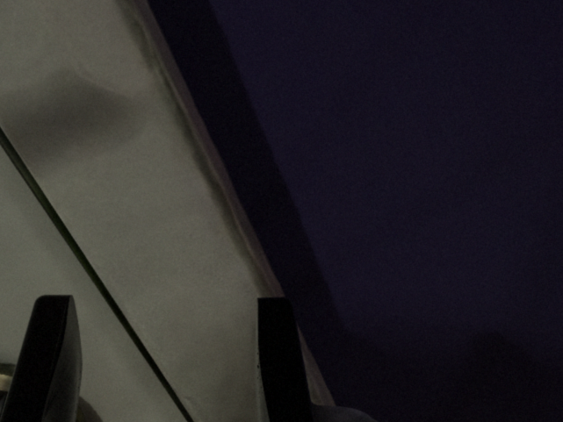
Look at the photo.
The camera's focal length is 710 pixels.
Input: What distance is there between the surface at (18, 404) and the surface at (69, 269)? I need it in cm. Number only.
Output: 9.5
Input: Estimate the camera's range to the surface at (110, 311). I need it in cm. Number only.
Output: 21.1
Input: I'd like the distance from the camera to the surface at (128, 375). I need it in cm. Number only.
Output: 22.7
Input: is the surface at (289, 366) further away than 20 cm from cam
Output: no
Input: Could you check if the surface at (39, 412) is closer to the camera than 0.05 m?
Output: no
